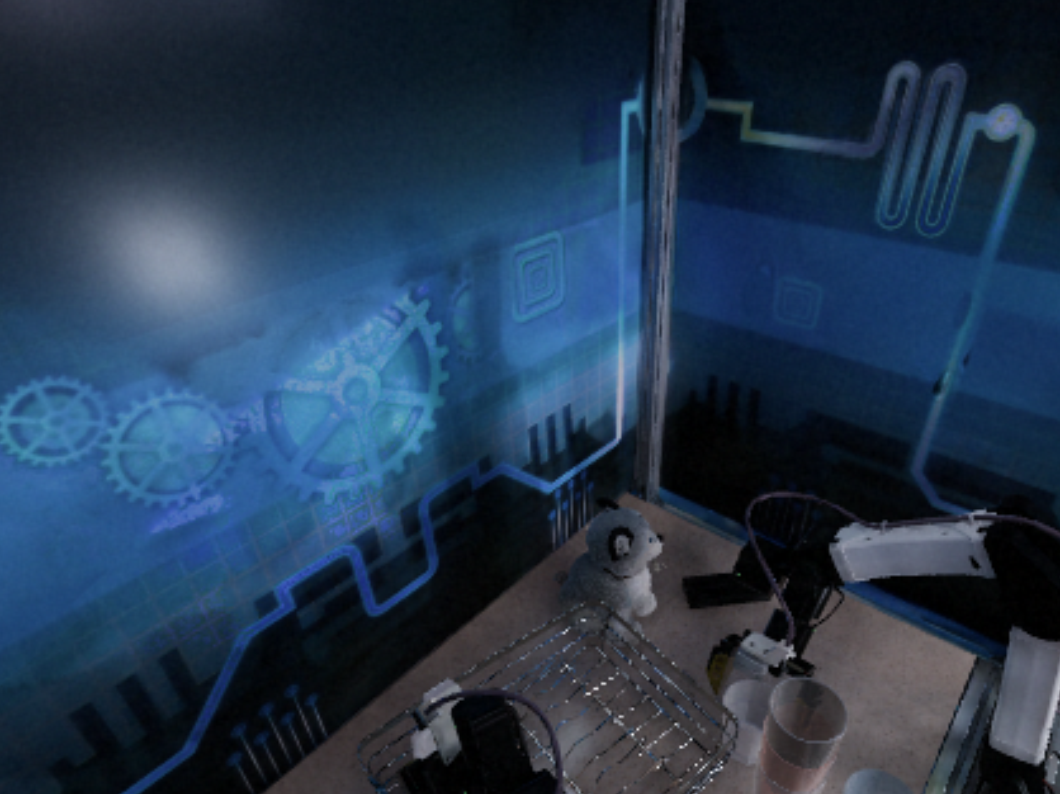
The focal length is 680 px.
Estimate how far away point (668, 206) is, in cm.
112.3
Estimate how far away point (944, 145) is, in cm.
86.0
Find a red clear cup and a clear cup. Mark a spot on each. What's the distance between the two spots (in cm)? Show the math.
Red clear cup: at (800, 777), depth ≈ 74.8 cm
Clear cup: at (795, 726), depth ≈ 81.7 cm
Difference across the image ≈ 3.2 cm
Depth difference = 81.7 - 74.8 = 6.9 cm
Straight-line distance = √(difference across the image² + depth difference²) = √(3.2² + 6.9²) = 7.6 cm
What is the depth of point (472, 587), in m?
1.137
